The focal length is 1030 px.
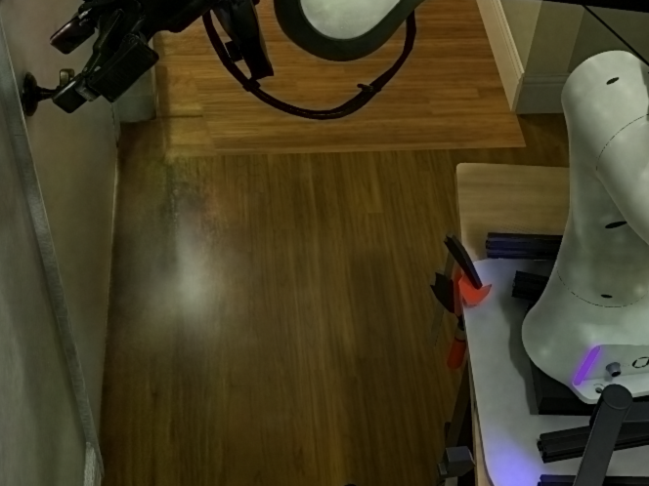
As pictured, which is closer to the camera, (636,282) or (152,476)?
(636,282)

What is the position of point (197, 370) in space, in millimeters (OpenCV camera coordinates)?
(-280, 283, 2301)

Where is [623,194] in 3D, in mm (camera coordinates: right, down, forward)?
(293, -47, 1010)

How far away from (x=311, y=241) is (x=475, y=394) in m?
1.287

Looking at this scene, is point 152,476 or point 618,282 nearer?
point 618,282

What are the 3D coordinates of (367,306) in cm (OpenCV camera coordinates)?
(10.3, 15.1, 243.9)

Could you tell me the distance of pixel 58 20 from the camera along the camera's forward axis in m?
1.827

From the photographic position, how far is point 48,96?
58.79 inches

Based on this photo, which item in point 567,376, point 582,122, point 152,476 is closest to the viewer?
point 582,122

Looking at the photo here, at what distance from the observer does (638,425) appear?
0.876 m

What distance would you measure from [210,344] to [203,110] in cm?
79.5

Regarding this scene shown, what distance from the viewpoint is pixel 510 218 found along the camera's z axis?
1.537m

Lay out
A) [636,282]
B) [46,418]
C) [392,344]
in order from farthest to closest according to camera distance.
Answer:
[392,344]
[46,418]
[636,282]

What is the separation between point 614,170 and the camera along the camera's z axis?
1.020 m

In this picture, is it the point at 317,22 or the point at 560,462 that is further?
the point at 560,462

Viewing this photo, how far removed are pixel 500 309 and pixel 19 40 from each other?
0.775 meters

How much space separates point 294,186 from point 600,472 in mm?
1927

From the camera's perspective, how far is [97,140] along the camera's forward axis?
232.9 centimetres

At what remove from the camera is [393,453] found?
2186mm

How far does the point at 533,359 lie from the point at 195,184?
5.063 ft

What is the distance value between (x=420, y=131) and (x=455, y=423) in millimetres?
1215

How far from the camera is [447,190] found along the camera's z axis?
270.4 cm

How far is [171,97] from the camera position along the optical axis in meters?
2.896
